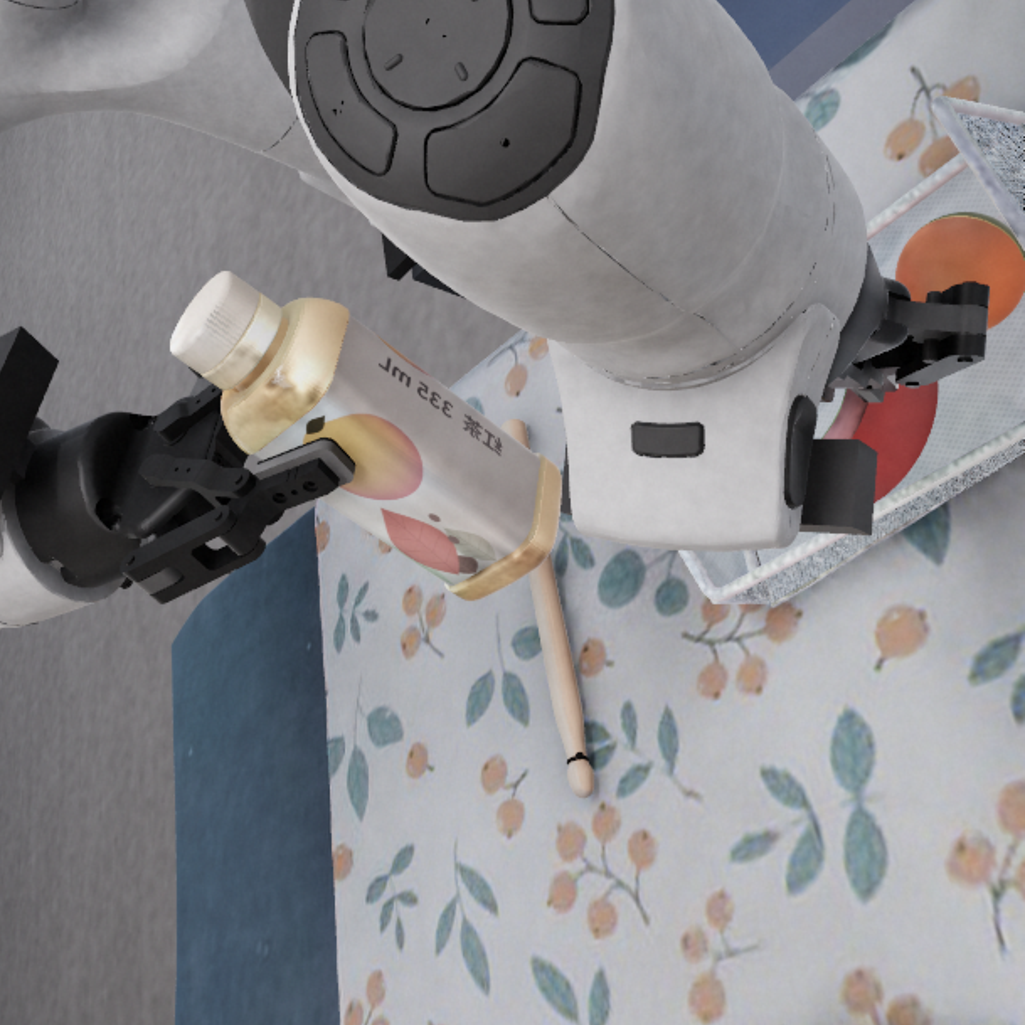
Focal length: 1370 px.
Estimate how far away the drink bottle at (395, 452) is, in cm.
58.3
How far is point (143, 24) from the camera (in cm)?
81.6
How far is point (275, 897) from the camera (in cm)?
96.9
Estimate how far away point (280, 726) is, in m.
1.011
